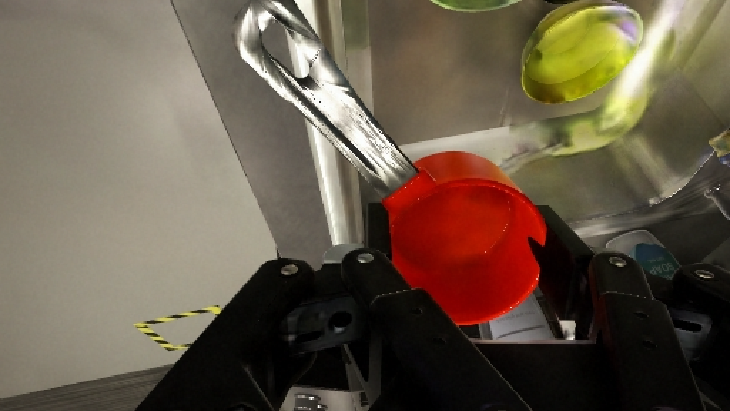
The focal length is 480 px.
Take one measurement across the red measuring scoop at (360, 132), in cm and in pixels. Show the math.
Real size ≈ 12.6 cm
Edge pixels: (239, 11), (526, 298)
Apparent size = sqrt((526 - 239)^2 + (298 - 11)^2) = 406 px
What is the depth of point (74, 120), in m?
1.371
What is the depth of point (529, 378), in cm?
8.5
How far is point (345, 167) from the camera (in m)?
0.386
